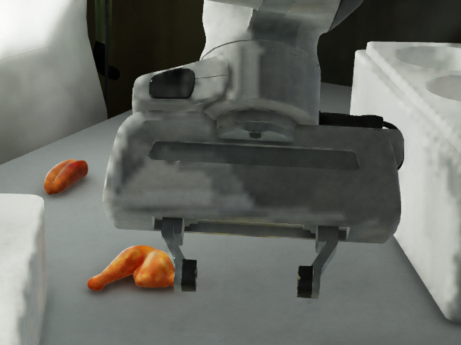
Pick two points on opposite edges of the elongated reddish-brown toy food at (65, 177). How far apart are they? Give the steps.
True size ≈ 2.5 cm
Endpoints: (57, 164), (71, 185)
Apparent size = sqrt((71 - 57)^2 + (185 - 164)^2) = 25 px
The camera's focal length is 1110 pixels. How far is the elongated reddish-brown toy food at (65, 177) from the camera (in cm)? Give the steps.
Distance = focal length * true size / apparent size = 1110 * 2.5 / 25 = 111.0 cm
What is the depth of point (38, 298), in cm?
77.5
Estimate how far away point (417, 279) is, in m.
0.91
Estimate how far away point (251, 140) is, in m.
0.76
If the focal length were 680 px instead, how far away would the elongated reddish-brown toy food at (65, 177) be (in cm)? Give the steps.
Distance = focal length * true size / apparent size = 680 * 2.5 / 25 = 68.0 cm
